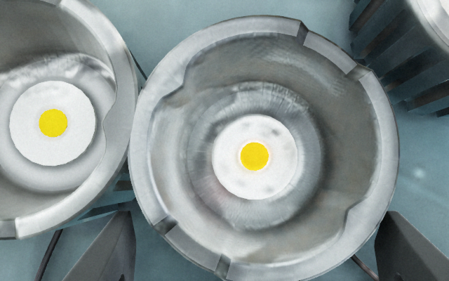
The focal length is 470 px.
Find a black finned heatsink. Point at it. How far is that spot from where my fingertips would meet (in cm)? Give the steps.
Where the fingertips would meet: at (256, 225), depth: about 12.2 cm
Black finned heatsink: at (293, 109), depth: about 14.1 cm
Ahead = object depth - fingertip depth = 14.1 - 12.2 = 1.9 cm
Right of the fingertips: about 1.2 cm
Down from the fingertips: about -3.1 cm
Distance = sqrt(ahead^2 + right^2 + down^2) = sqrt(1.9^2 + 1.2^2 + (-3.1)^2) = 3.8 cm
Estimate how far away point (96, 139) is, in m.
0.140
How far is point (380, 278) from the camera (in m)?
0.120
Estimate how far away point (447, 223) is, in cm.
15.9
